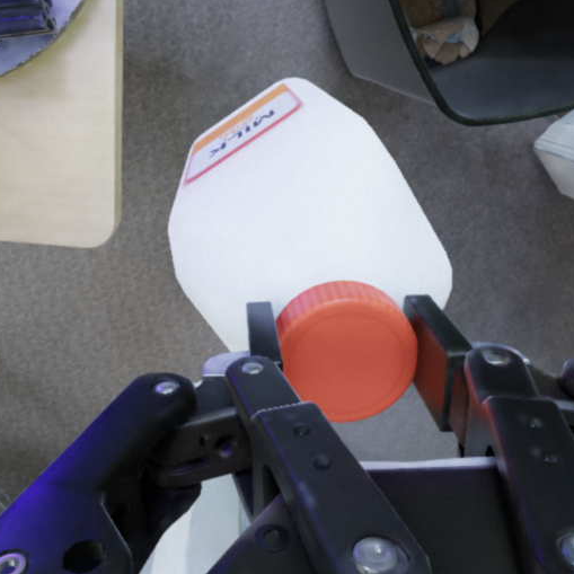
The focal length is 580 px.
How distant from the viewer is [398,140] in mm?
1145

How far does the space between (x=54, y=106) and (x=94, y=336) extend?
949 mm

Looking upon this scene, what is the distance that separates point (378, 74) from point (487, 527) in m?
0.807

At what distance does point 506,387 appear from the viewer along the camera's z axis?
0.117 m

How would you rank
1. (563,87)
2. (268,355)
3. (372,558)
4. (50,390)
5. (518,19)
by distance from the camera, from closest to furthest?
(372,558) → (268,355) → (563,87) → (518,19) → (50,390)

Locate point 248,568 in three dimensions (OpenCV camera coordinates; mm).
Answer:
(-5, 38, 77)

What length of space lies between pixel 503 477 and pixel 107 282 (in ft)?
3.953

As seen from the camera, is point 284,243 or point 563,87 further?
point 563,87

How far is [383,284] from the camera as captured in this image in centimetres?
16.8

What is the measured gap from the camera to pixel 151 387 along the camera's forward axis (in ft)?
0.381

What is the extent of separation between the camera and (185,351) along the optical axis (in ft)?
4.250

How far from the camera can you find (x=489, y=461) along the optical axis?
0.331 feet

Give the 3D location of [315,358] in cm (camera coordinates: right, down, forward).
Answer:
(0.7, 1.9, 15.5)

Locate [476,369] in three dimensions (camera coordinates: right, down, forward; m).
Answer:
(0.039, 0.017, 0.123)

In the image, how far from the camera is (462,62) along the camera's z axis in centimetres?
90.6

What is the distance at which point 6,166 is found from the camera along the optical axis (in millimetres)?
404

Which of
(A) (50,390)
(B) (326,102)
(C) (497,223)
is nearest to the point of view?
(B) (326,102)

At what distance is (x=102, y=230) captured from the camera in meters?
0.427

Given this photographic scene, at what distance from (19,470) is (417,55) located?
1348 mm

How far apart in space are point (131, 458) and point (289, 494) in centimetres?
3.0

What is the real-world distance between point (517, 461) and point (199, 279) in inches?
4.90

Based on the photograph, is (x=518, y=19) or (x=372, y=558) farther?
(x=518, y=19)

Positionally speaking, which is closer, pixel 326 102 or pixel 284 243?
pixel 284 243
